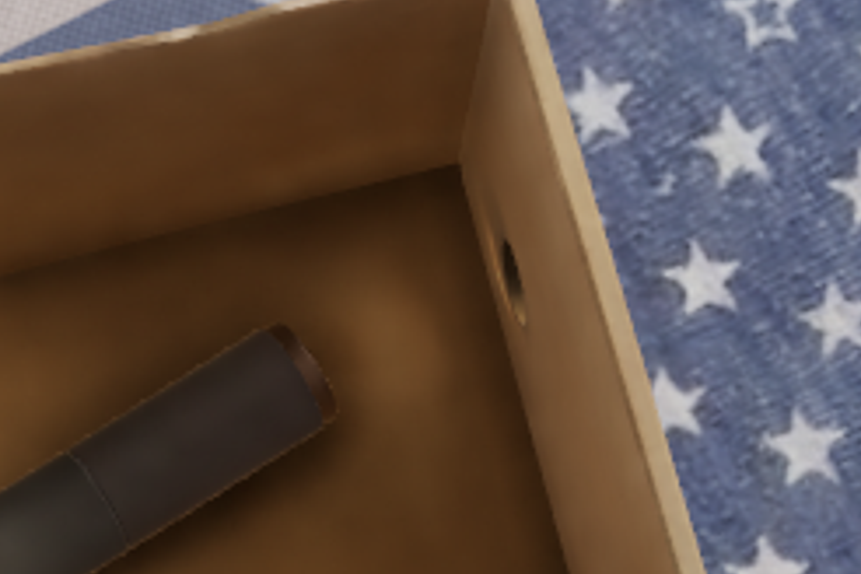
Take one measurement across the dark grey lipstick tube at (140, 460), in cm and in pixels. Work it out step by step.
Real span: about 2.2 cm
Edges: (115, 420), (178, 520)
Apparent span = sqrt((178 - 115)^2 + (520 - 420)^2) = 118 px
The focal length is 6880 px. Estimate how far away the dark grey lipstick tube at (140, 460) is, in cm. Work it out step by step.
Depth = focal length * real span / apparent span = 6880 * 2.2 / 118 = 128.3 cm
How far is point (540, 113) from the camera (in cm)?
118.3
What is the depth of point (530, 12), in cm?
118.8
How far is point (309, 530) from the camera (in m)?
1.271
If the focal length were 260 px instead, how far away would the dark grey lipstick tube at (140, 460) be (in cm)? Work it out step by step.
Depth = focal length * real span / apparent span = 260 * 2.2 / 118 = 4.8 cm
